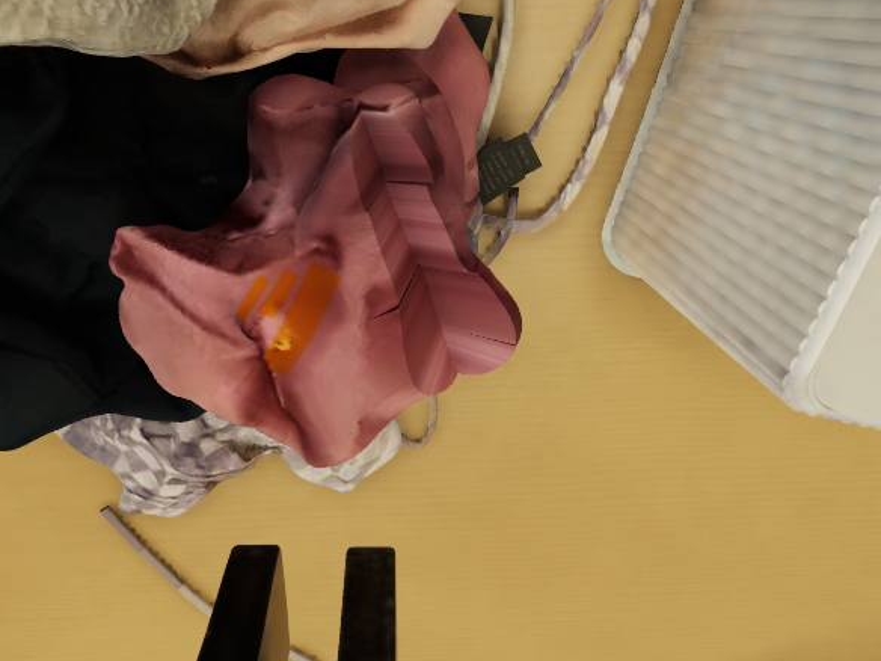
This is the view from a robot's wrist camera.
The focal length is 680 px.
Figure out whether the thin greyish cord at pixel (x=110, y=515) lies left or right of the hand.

left

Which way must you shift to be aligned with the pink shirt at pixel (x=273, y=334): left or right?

left

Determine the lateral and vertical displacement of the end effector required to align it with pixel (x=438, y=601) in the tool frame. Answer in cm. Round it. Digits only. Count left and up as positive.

[-4, -28]

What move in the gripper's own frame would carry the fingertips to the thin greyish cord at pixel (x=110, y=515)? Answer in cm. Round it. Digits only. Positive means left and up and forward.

[16, -20, 25]

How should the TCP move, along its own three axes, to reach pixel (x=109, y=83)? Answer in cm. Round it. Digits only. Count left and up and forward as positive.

[10, 6, 20]

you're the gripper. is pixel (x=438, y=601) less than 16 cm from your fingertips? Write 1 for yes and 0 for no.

0

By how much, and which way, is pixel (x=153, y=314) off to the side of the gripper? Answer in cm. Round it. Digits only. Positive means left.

8

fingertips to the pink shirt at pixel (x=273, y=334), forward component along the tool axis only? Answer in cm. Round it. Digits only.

15

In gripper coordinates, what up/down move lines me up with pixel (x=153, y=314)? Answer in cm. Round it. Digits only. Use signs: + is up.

-2

